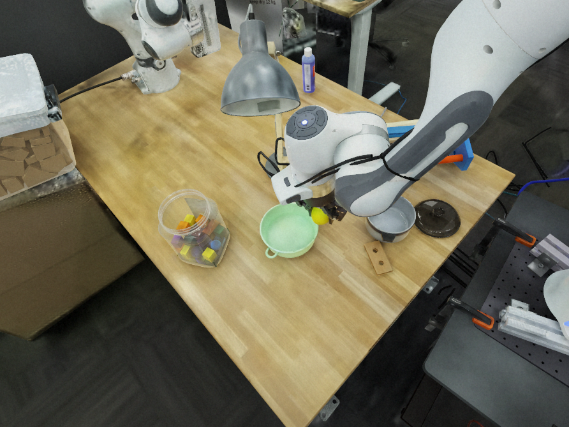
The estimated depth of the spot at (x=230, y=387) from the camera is 1429 millimeters.
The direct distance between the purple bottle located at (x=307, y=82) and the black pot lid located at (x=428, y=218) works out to 662 millimeters.
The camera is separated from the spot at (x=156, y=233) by 973 millimeters.
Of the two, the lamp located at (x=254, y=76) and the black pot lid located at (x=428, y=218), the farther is the black pot lid.
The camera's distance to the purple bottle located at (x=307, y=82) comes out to 1215 millimeters.
